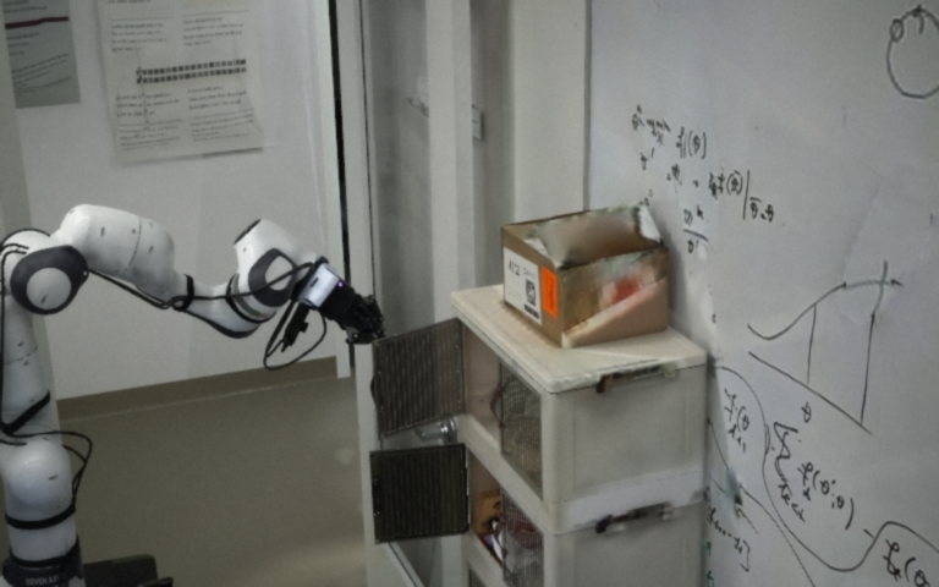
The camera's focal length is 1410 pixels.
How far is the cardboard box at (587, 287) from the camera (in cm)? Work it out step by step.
Actual size ≈ 23.2 cm
Opposite edges: (574, 212), (598, 343)
Apparent size = sqrt((598 - 574)^2 + (343 - 212)^2) = 133 px
Distance from the camera = focal length * actual size / apparent size = 1410 * 23.2 / 133 = 246.0 cm
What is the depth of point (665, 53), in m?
2.425
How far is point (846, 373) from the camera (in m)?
2.040
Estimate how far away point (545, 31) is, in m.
2.935
